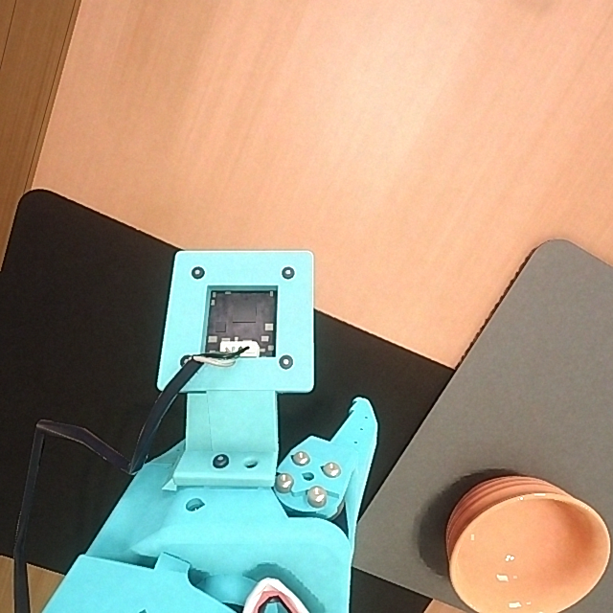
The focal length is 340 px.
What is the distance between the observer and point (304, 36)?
0.193m

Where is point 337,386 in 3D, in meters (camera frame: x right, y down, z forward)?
(0.022, 0.057, 0.243)

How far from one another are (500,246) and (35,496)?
382mm

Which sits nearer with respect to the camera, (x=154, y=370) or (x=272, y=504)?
(x=272, y=504)

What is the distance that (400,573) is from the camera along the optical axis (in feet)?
0.925

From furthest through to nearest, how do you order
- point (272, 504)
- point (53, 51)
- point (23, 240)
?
point (53, 51), point (23, 240), point (272, 504)

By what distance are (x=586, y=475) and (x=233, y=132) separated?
1.154ft

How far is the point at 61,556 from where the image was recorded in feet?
0.906

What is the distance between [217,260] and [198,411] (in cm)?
4.4

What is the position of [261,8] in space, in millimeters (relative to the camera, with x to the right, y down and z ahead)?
(-25, -165, 189)

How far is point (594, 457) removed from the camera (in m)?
0.258

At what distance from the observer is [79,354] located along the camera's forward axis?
235 mm

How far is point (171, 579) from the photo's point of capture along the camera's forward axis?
7.4cm

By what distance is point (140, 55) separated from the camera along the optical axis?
194 mm

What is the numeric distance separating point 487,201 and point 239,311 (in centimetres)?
18.6

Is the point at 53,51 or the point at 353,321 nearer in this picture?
the point at 353,321

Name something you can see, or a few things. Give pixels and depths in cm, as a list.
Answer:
- orange bowl [515,522]: 26.1 cm

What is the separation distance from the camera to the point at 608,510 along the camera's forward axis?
0.271m
